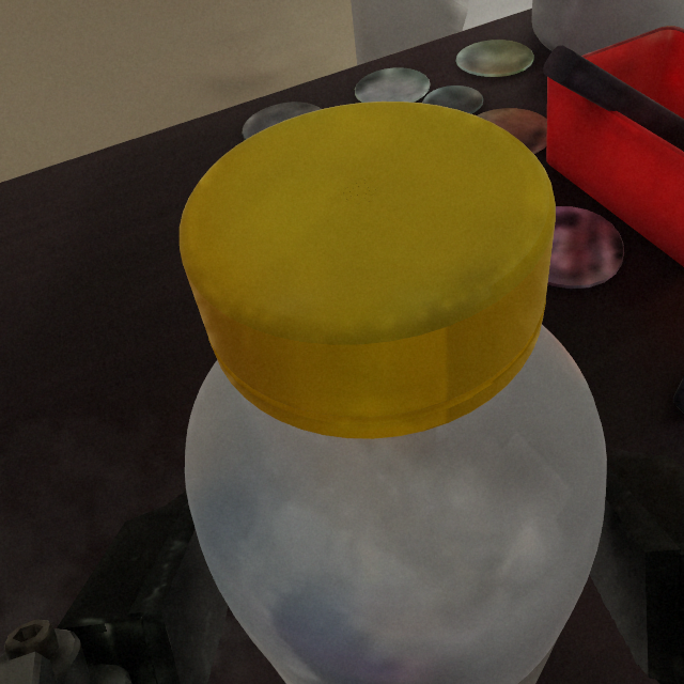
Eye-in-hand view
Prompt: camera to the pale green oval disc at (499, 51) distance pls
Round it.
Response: I'd say 46 cm.

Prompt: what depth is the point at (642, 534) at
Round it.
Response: The point at (642, 534) sits about 8 cm away.

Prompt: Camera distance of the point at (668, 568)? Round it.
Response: Maybe 8 cm.

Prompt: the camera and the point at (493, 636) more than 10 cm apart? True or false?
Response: false

